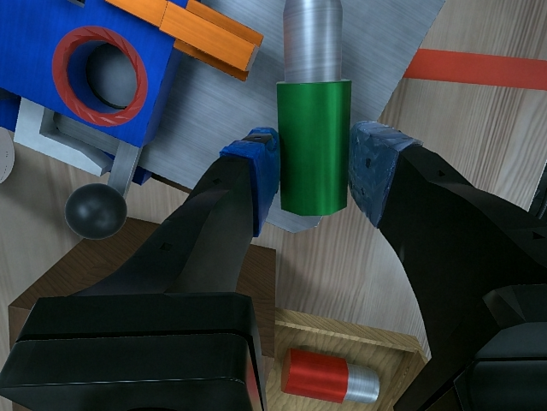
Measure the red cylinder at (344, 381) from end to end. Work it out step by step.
True span ≈ 6.6 cm
Edges: (282, 369), (379, 388)
Apparent span = sqrt((379 - 282)^2 + (388 - 369)^2) = 99 px
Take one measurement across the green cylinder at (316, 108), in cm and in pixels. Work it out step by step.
True span ≈ 2.2 cm
Edges: (277, 108), (350, 108)
Apparent span = 350 - 277 = 73 px
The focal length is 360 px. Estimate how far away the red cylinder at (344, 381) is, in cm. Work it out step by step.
Depth = focal length * true span / apparent span = 360 * 6.6 / 99 = 24.0 cm
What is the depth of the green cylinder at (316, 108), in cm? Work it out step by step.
Depth = focal length * true span / apparent span = 360 * 2.2 / 73 = 10.8 cm
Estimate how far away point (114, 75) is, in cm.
14.0
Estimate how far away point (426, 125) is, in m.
0.274
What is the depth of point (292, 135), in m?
0.106
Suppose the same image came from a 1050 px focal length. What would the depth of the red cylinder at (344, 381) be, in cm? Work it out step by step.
Depth = focal length * true span / apparent span = 1050 * 6.6 / 99 = 70.0 cm
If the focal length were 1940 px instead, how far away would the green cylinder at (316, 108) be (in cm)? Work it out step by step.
Depth = focal length * true span / apparent span = 1940 * 2.2 / 73 = 58.5 cm
